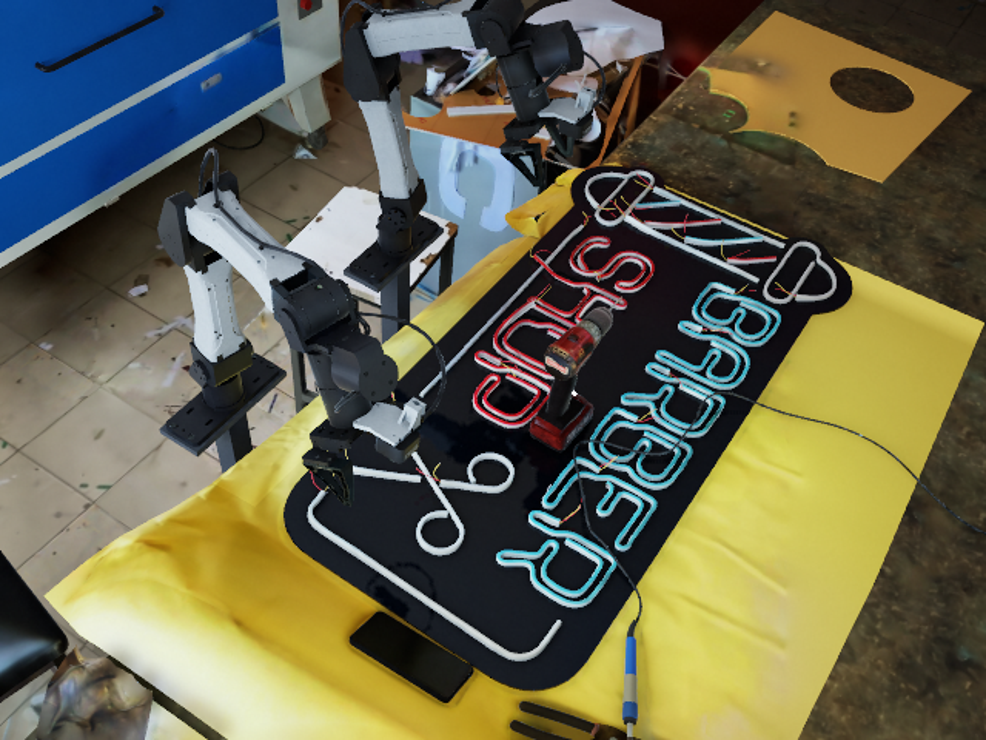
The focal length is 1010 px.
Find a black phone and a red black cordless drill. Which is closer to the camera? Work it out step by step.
Black phone: pixel (392, 632), depth ≈ 138.2 cm
Red black cordless drill: pixel (558, 410), depth ≈ 156.6 cm
Comparison: 138.2 < 156.6
Answer: black phone
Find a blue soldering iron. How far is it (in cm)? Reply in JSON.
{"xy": [630, 682], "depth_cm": 135.8}
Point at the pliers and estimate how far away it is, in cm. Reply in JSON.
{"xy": [583, 723], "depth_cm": 132.2}
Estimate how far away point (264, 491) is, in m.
1.55
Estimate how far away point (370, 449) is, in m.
1.61
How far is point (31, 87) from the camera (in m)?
2.49
